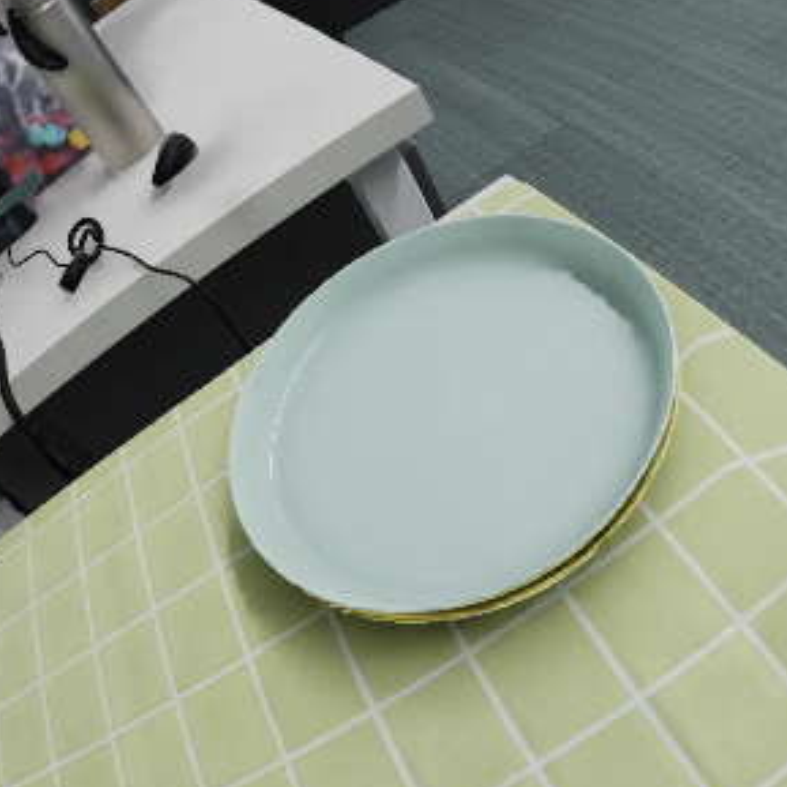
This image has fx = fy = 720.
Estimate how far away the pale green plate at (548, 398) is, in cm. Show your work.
Physical size ≈ 18.4 cm
Opposite edges: (239, 522), (666, 308)
Size in pixels = √((666 − 239)² + (522 − 308)²) = 478 px
Distance = focal length × physical size ÷ size in pixels = 720 × 18.4 ÷ 478 = 27.7 cm
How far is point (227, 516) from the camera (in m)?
0.310
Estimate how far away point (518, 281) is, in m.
0.314
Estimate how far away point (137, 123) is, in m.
0.615
